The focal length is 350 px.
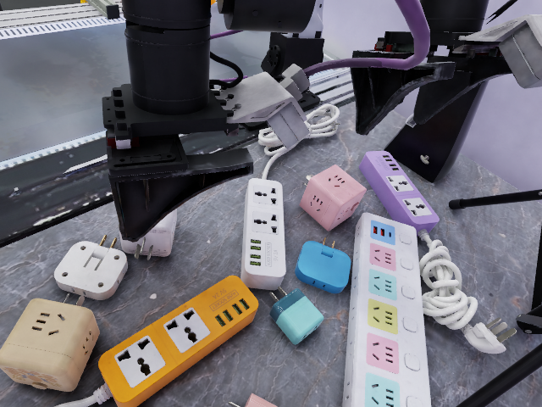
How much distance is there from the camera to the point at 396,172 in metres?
0.584

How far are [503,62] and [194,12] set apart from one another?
0.999 ft

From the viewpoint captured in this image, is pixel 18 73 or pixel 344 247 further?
pixel 18 73

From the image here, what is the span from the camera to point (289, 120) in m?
0.283

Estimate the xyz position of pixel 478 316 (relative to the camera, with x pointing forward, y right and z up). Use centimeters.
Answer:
(46.6, 26.3, -14.4)

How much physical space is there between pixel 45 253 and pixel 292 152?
15.65 inches

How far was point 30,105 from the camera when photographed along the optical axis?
551 millimetres

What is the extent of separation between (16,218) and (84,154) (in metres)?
0.133

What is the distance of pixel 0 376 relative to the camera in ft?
1.008

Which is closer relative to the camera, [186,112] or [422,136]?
[186,112]

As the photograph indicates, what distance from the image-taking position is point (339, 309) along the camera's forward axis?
42.8 centimetres

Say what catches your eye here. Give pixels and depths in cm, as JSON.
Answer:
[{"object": "orange power strip", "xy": [128, 366], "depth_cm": 30.9}, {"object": "pink cube socket adapter", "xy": [326, 208], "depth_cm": 48.7}, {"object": "long white power strip", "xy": [388, 244], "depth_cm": 47.5}, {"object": "purple power strip", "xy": [397, 183], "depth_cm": 56.5}, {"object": "black music stand", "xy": [517, 370], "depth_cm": 31.9}, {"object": "white flat square plug", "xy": [104, 273], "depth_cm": 37.7}]

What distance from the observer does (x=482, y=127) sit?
0.743 meters

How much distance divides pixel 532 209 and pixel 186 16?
2.225 ft

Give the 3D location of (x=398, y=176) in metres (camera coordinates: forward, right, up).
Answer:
(0.577, 0.203, 0.043)

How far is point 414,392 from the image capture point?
351 mm

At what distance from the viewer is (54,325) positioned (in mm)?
293

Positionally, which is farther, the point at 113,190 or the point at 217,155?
the point at 217,155
